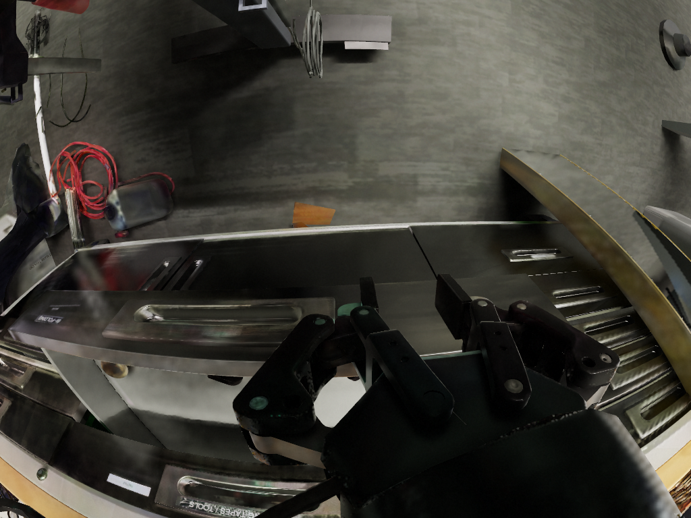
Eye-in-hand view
**Question:** what is distance of the dark grey rounded box near [126, 204] to the camera
Use a full sentence.
**Answer:** In camera coordinates, the dark grey rounded box near [126, 204] has a depth of 82.6 centimetres.

**Question:** The spot at [231, 48] is how far from the camera? Use a full sentence.
**Answer:** Relative to the camera, the spot at [231, 48] sits at a depth of 62.0 centimetres.

**Question:** Which of these two is further from the camera: the spot at [357, 291], the spot at [420, 56]? Use a full sentence.
**Answer:** Of the spot at [357, 291] and the spot at [420, 56], the one with the larger depth is the spot at [420, 56].

**Question:** Can you tell me which is farther away, the spot at [152, 100] or the drawer near [48, 421]? Use a full sentence.
**Answer:** Between the spot at [152, 100] and the drawer near [48, 421], the one lying at greater depth is the spot at [152, 100].

